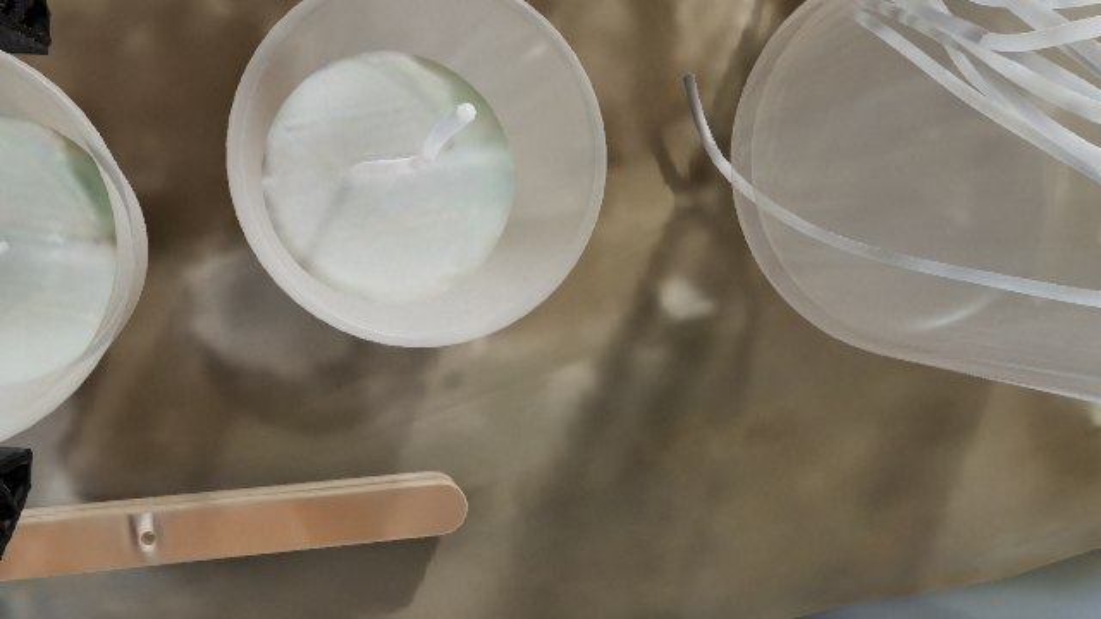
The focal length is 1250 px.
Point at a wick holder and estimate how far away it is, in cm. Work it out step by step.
Position in the image: (276, 516)
Edge pixels: (229, 500), (235, 556)
Apparent span = √((235 − 229)² + (556 − 500)²) = 56 px
Actual span ≈ 1.1 cm
Distance from the camera = focal length × actual span ÷ apparent span = 1250 × 1.1 ÷ 56 = 24.6 cm
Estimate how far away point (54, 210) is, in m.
0.214
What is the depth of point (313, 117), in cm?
23.0
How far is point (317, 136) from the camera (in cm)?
23.0
